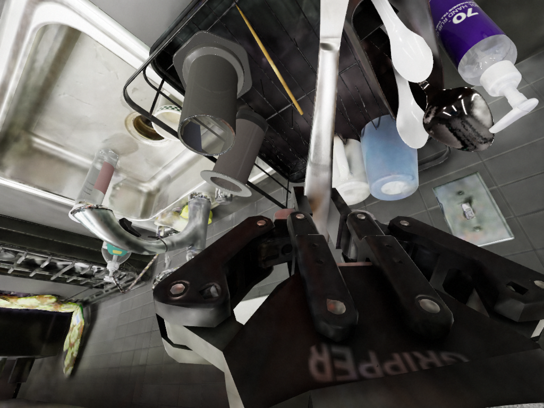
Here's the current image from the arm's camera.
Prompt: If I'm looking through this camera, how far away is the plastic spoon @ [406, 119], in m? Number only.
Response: 0.309

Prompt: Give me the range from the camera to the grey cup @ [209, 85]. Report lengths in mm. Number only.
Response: 294

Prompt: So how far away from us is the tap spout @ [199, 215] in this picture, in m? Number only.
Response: 0.667

